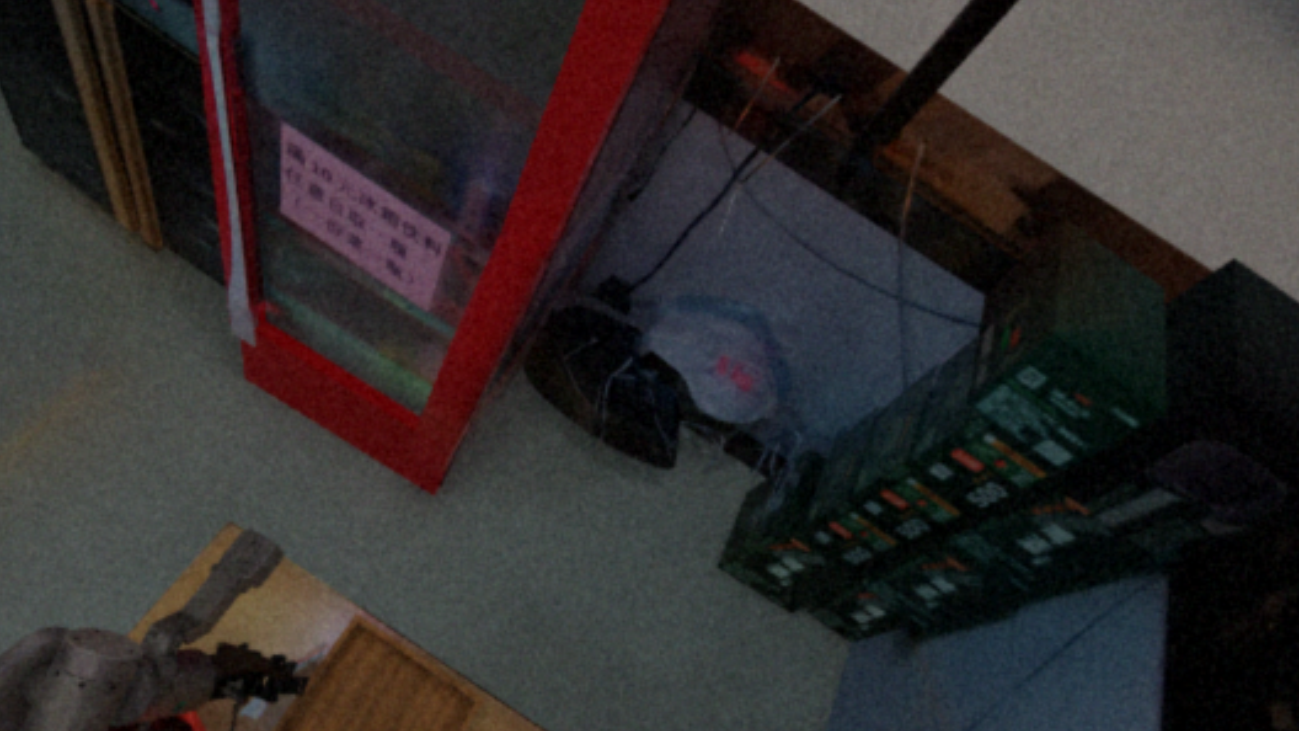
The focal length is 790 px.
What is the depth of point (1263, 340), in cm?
116.0
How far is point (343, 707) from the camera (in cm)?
98.2
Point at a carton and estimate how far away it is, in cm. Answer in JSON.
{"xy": [758, 542], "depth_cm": 190.3}
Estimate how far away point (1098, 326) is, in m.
1.20
